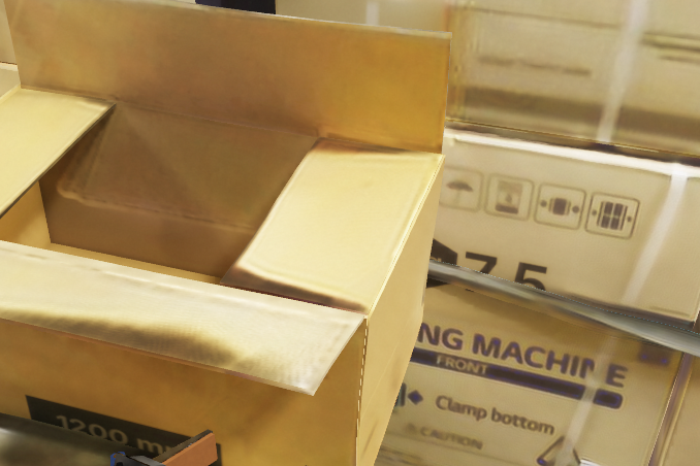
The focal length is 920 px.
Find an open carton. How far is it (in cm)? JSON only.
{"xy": [98, 188], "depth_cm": 123.7}
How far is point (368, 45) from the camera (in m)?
0.996
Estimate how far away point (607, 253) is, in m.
1.210
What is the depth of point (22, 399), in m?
1.026
